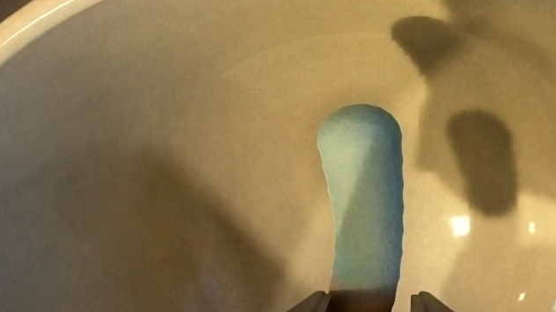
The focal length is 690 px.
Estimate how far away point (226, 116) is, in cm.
12.2
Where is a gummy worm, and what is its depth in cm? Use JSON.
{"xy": [367, 142], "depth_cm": 8.9}
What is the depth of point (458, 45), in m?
0.11
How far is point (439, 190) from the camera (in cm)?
13.5
